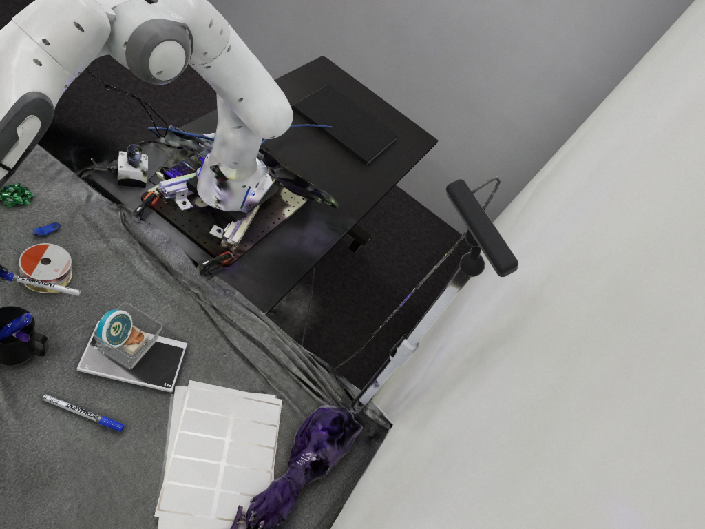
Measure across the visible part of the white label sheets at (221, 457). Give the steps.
Actual size ~ 27.9 cm
Edge pixels: (207, 526), (236, 390)
Size in the image = sqrt((236 - 207)**2 + (526 - 390)**2) = 139 px
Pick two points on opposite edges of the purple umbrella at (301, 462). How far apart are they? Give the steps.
Actual size ~ 30.9 cm
Edge pixels: (246, 524), (349, 411)
Size in the image = sqrt((349 - 246)**2 + (524 - 411)**2) = 153 px
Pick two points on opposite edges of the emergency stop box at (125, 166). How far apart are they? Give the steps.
Actual size ~ 10.4 cm
Edge pixels: (107, 166), (148, 166)
Size in the image = 148 - 107 = 41 px
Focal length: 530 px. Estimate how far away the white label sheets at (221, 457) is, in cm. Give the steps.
Depth = focal length * actual size / size in the image = 530 * 27.9 / 139 = 106.4 cm
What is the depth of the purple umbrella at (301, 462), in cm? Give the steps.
Depth = focal length * actual size / size in the image = 530 * 30.9 / 153 = 107.0 cm
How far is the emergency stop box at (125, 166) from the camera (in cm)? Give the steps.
Depth = focal length * actual size / size in the image = 530 * 10.4 / 41 = 134.4 cm
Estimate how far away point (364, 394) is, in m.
1.20
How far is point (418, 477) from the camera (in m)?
0.71
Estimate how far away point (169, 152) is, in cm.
154.2
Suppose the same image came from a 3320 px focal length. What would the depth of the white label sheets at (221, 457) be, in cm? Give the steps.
Depth = focal length * actual size / size in the image = 3320 * 27.9 / 139 = 666.4 cm
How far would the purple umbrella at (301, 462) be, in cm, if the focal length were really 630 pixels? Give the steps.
Depth = focal length * actual size / size in the image = 630 * 30.9 / 153 = 127.2 cm
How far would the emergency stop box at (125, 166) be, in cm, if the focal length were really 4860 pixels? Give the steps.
Depth = focal length * actual size / size in the image = 4860 * 10.4 / 41 = 1232.8 cm
